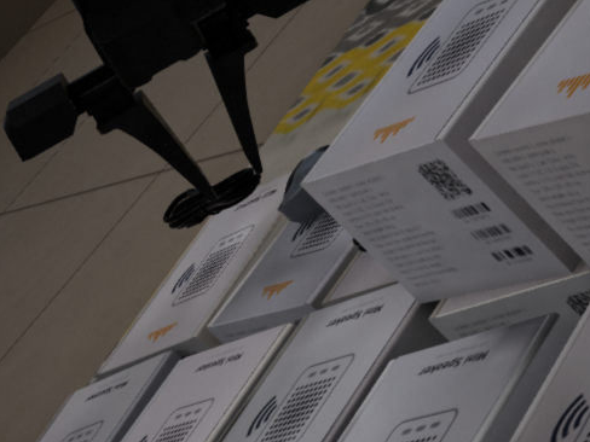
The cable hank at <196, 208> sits 126.7 centimetres from the camera.
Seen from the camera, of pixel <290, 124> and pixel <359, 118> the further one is pixel <290, 124>.
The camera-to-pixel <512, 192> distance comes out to 95.6 centimetres.
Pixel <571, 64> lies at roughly 88.5 centimetres from the camera.
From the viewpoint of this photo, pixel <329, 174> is 103.0 centimetres away.
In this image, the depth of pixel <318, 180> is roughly 104.1 centimetres.
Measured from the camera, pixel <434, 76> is 101.9 centimetres away.
